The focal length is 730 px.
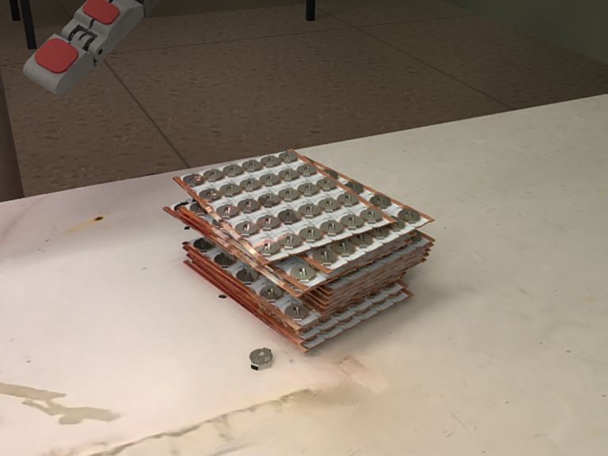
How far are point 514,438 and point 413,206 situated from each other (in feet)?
1.034

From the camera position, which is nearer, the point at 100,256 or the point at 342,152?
the point at 100,256

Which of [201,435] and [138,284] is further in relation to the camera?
[138,284]

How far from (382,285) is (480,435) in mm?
147

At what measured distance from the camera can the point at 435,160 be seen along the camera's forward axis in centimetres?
84.4

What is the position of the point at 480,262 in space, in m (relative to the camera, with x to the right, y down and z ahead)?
(0.160, 0.031, 0.658)

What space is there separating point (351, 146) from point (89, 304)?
0.400 metres

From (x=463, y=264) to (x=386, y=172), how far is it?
0.193 metres

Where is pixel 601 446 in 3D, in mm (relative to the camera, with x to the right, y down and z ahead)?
(193, 142, 472)

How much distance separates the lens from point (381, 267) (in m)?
0.555

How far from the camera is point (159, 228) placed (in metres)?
0.694

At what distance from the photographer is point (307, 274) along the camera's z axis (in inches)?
20.00

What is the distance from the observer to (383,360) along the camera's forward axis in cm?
53.9

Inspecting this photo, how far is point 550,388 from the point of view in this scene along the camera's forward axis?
518 millimetres

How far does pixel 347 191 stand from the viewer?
0.598m

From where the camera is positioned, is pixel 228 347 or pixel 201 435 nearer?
pixel 201 435

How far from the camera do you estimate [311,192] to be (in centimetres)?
59.0
